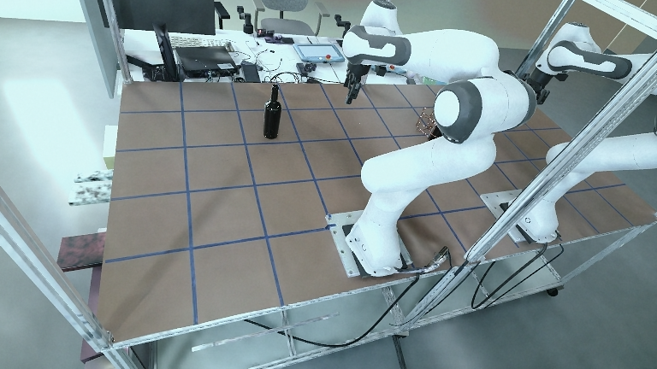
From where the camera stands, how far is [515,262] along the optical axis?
2.237 metres

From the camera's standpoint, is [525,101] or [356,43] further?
[356,43]

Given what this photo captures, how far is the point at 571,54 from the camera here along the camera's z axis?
3.652 ft

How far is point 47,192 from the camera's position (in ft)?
6.641

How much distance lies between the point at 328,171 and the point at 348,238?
1.193ft

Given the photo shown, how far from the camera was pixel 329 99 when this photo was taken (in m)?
1.810

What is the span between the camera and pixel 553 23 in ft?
6.729

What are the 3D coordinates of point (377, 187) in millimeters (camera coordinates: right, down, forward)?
(131, 8, 901)

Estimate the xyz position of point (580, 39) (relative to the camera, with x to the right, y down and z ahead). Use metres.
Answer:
(0.878, -0.505, 1.178)

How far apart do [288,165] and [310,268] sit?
1.574 feet

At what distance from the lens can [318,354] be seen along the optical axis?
1.591 m

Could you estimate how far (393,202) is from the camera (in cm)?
101.5

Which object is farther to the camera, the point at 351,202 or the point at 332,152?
the point at 332,152

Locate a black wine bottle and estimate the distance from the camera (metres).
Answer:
(275,112), 1.388 metres

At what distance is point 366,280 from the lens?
3.658ft

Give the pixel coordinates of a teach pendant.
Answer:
[328, 56]

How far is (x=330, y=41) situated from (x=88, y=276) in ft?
6.950

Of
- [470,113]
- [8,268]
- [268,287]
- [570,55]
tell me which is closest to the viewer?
[470,113]

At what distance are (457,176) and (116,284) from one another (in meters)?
0.949
